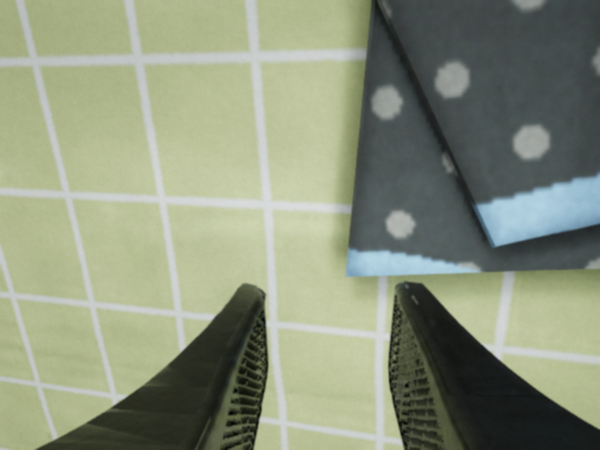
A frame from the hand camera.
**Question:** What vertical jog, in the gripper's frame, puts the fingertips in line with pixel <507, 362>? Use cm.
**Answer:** down 4.8 centimeters

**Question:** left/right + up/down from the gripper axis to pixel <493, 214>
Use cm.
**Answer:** right 4.3 centimeters, up 1.1 centimeters

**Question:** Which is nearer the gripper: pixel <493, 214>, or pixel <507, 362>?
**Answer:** pixel <493, 214>

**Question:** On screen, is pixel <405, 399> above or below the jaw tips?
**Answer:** below

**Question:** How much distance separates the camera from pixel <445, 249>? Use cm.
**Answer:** 15.7 centimeters

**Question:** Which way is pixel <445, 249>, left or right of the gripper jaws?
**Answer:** right

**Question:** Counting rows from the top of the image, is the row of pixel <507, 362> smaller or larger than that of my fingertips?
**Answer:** larger

